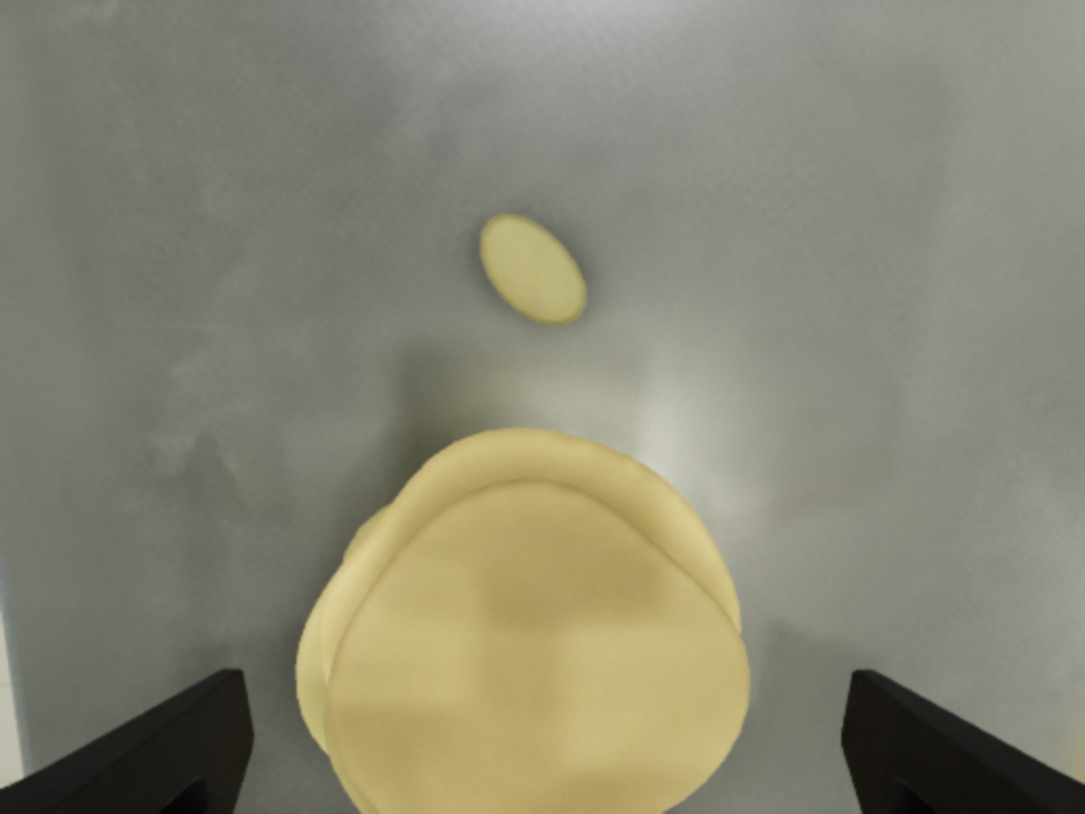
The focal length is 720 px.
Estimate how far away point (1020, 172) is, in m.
0.116
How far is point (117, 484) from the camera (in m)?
0.135
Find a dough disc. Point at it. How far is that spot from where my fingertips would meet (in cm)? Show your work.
Where the fingertips would meet: pixel (547, 702), depth ~ 10.9 cm
Dough disc: pixel (490, 634), depth ~ 11.4 cm
Ahead = object depth - fingertip depth = 11.4 - 10.9 = 0.5 cm
Right of the fingertips ~ -0.9 cm
Down from the fingertips ~ -0.8 cm
Distance = sqrt(ahead**2 + right**2 + down**2) = sqrt(0.5**2 + (-0.9)**2 + (-0.8)**2) = 1.3 cm
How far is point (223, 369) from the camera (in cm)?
12.8
